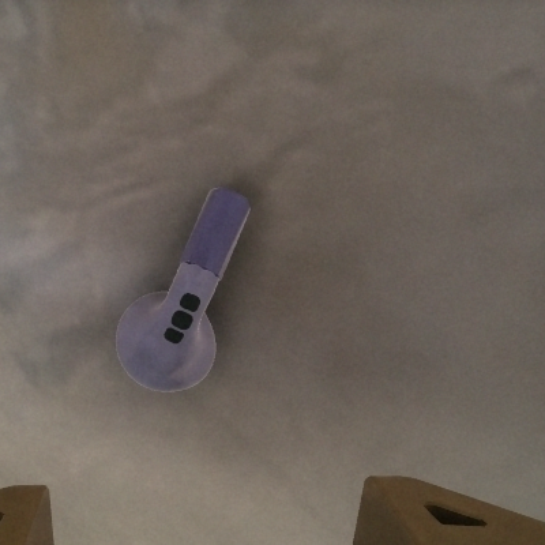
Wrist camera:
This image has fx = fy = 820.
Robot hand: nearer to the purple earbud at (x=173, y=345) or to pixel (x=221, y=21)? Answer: purple earbud at (x=173, y=345)
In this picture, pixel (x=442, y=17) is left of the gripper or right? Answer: right
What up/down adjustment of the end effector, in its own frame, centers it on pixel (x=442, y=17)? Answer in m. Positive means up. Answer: +0.048
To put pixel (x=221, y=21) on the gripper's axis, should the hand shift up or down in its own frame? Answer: up
